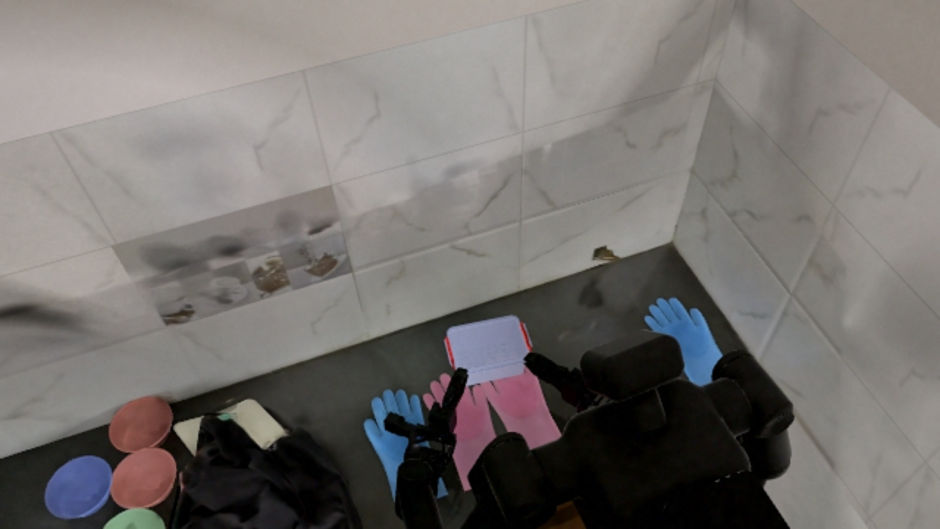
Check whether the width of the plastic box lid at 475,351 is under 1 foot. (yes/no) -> yes
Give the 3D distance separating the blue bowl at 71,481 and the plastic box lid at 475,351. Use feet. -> 3
